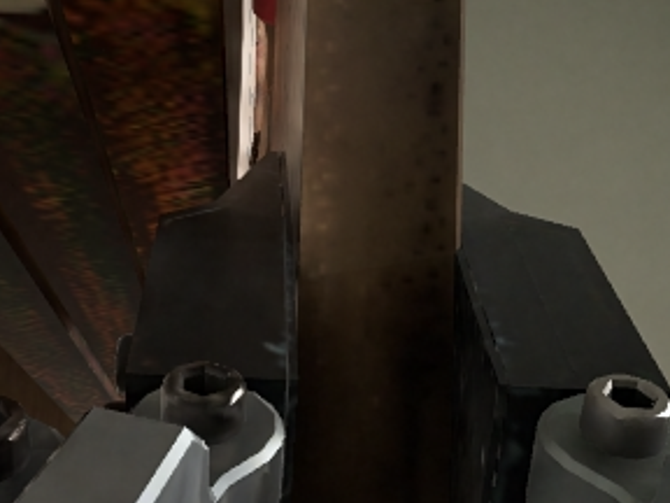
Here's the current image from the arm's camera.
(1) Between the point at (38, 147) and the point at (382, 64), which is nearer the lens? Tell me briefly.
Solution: The point at (382, 64) is nearer.
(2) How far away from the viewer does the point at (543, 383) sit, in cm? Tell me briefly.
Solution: Maybe 7.7 cm.
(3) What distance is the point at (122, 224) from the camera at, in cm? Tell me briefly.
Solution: About 20.3 cm from the camera.
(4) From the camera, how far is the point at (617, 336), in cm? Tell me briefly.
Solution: 8.3 cm from the camera.
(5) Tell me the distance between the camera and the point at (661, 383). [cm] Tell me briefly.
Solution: Its depth is about 7.8 cm.
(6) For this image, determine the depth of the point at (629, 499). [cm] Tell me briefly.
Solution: Approximately 6.5 cm.
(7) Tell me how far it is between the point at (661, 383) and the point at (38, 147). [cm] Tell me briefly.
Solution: approx 11.4 cm
